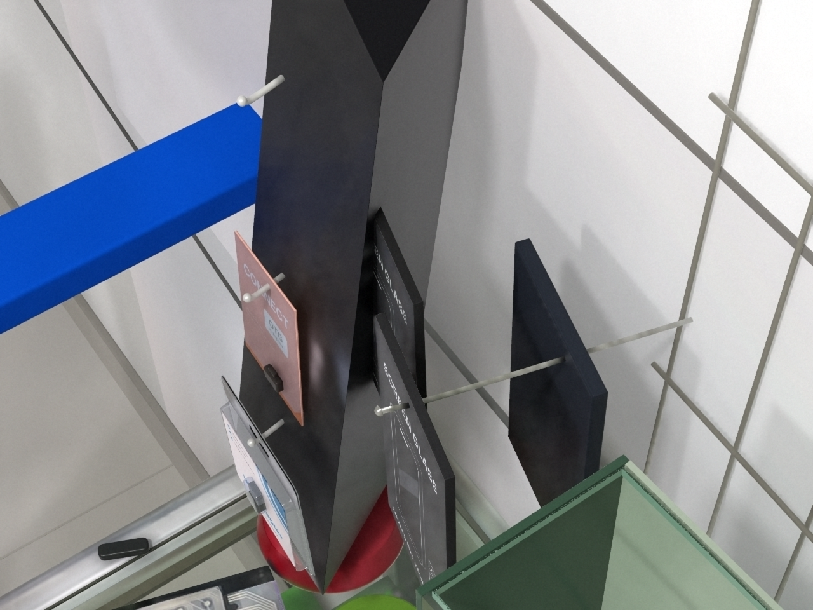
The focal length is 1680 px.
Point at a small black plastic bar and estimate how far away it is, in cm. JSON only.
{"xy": [143, 549], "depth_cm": 115.3}
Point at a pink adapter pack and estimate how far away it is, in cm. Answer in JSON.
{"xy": [275, 319], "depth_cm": 94.0}
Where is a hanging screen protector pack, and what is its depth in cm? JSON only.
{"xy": [422, 509], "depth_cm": 82.1}
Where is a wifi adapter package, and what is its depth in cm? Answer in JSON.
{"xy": [268, 484], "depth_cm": 102.4}
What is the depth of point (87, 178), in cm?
117.0
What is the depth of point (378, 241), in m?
0.819
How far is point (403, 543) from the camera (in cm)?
115.4
